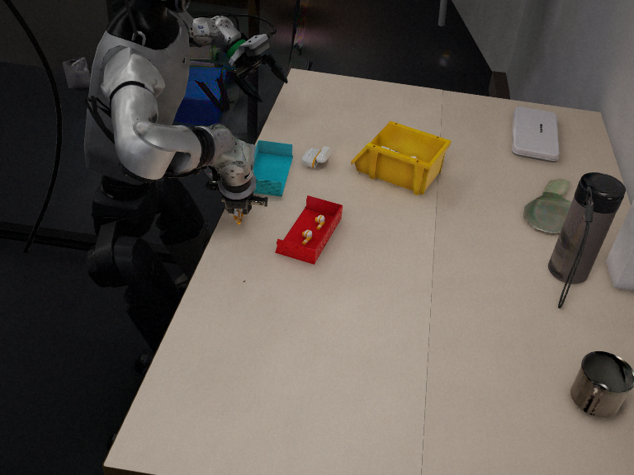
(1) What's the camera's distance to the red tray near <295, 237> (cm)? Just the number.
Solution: 124.4
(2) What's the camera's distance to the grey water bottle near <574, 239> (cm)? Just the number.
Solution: 114.6
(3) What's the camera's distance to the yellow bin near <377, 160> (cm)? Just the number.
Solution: 138.4
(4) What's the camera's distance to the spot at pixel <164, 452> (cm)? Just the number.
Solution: 88.5
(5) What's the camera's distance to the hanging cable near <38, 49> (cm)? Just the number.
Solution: 83.5
